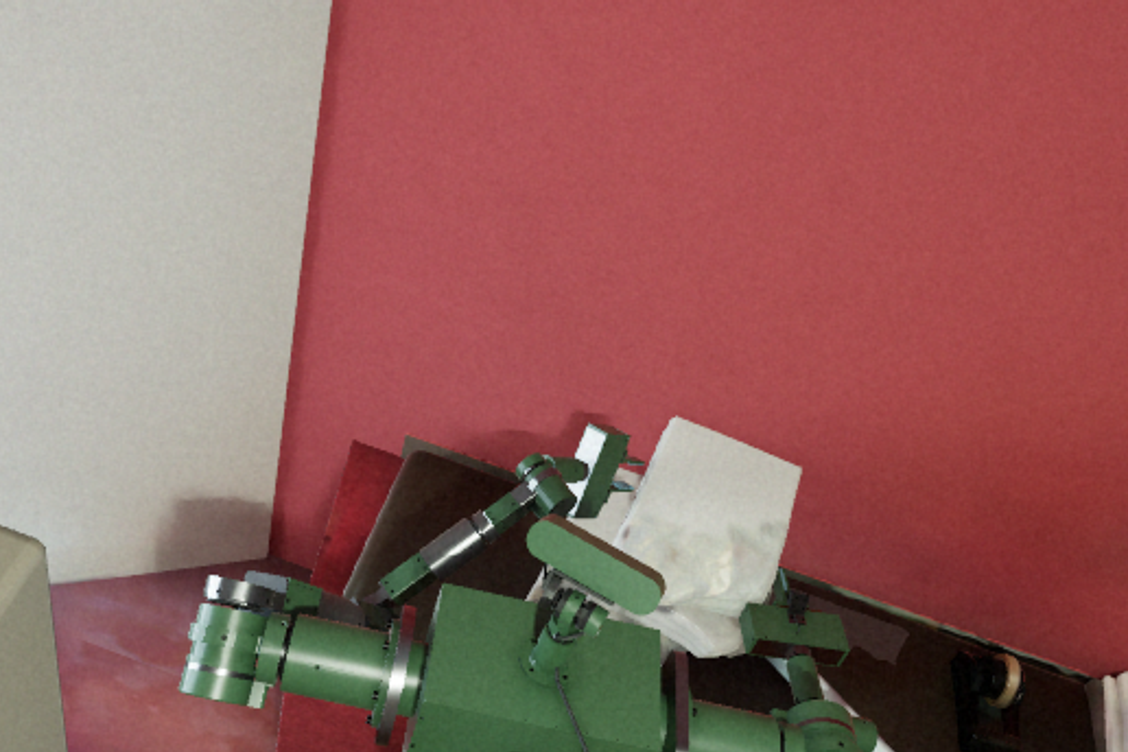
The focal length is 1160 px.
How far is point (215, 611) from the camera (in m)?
1.367
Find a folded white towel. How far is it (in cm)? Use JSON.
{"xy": [1098, 731], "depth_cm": 211.0}
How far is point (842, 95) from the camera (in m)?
1.636
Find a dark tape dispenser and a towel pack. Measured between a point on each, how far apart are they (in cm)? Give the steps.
Dark tape dispenser: pixel (978, 726), depth ≈ 202.6 cm
Towel pack: pixel (694, 484), depth ≈ 196.2 cm
Offset across the image ≈ 66.5 cm
Depth offset = 202.6 - 196.2 = 6.4 cm
Distance = √(offset across the image² + depth offset²) = √(66.5² + 6.4²) = 66.8 cm
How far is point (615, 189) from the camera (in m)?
1.843
